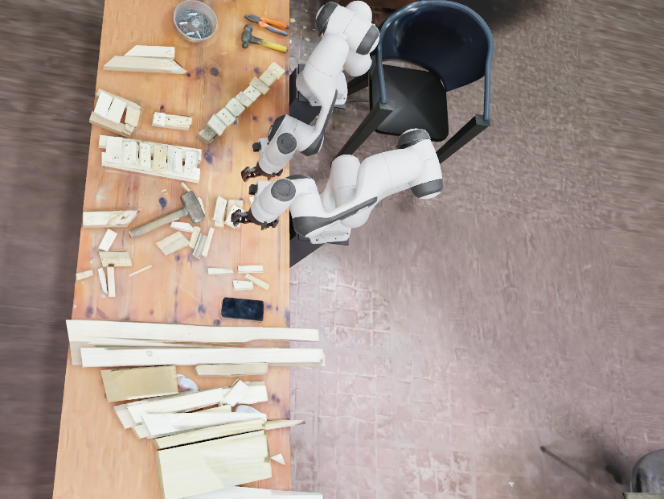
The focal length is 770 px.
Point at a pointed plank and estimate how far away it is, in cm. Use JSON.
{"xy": [170, 68], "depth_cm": 292.3}
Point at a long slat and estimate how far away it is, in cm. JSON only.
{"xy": [238, 334], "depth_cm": 267.2}
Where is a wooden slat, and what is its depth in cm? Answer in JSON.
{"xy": [129, 387], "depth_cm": 247.4}
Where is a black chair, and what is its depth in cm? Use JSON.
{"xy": [458, 55], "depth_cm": 373.0}
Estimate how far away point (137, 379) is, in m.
2.491
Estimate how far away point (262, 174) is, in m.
2.685
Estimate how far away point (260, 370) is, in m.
2.631
